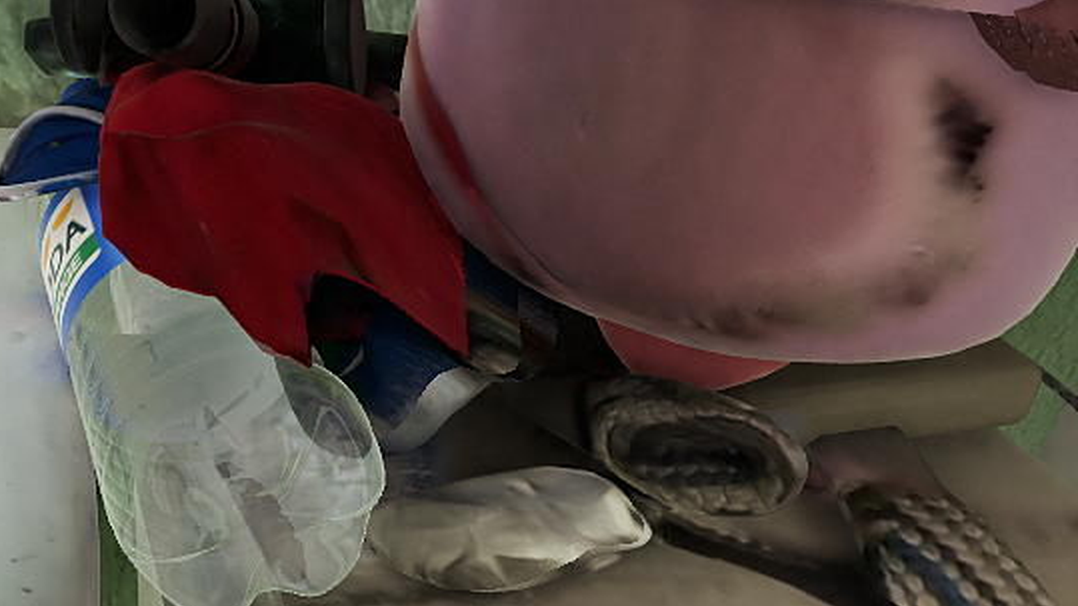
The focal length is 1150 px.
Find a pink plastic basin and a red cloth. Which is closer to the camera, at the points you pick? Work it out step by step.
Pink plastic basin: at (795, 167), depth: about 33.9 cm
Red cloth: at (351, 201), depth: about 37.3 cm
Depths: 33.9 < 37.3
Answer: pink plastic basin
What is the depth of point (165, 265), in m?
0.365
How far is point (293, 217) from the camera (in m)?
0.357
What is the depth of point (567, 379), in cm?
46.4
